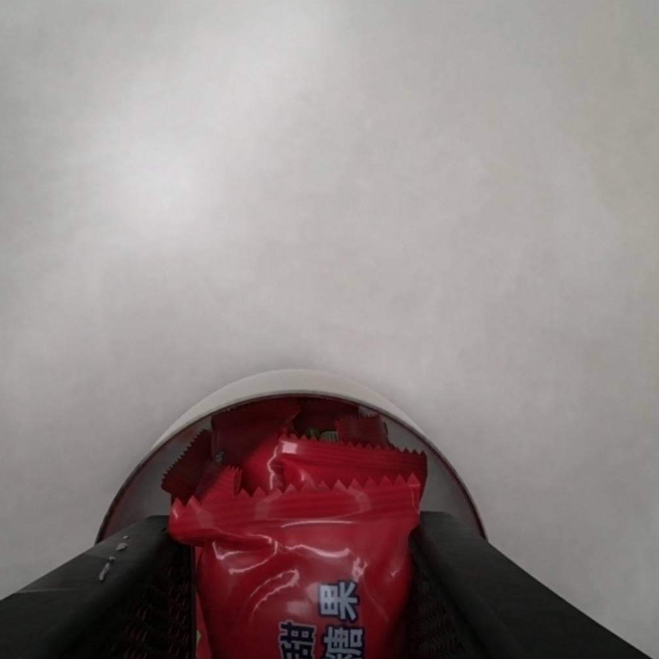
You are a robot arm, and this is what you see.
what depth is the red candy at (255,583) at
Report lengths in centimeters.
5.9
Please give distance of the spot at pixel (249,427) from the red candy at (255,583). Report lengths in centimeters.
5.6
What's the depth to the spot at pixel (3,656)? Report lengths in centimeters.
3.5
Less than 5 centimeters from the camera: is that where the spot at pixel (333,444) is? Return a boolean.
False
